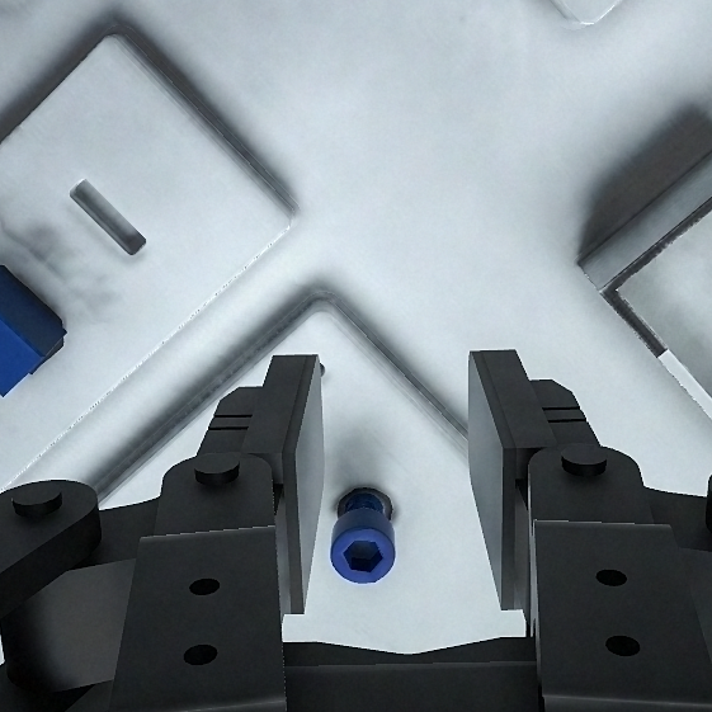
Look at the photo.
Prompt: Could you check if point (307, 611) is closer to the camera than 4 inches? Yes or no?
Response: No.

Prompt: Could you estimate how far the small blue fastener seen at (356, 543) is from the camera?
Response: 8.2 inches.

Prompt: How far back from the lens is point (126, 650)?
Response: 3.1 inches.

Prompt: How far is point (697, 150) from where the picture was taken?
Response: 7.9 inches.

Prompt: Depth-wise, which is further back, point (359, 696) or point (67, 375)?
Response: Point (67, 375).

Prompt: please estimate depth for point (317, 609)
Response: 9.0 inches.

Prompt: What distance separates point (698, 67) from point (67, 375)?
Response: 5.5 inches.

Prompt: Report the depth value at point (698, 67).
Response: 7.7 inches.

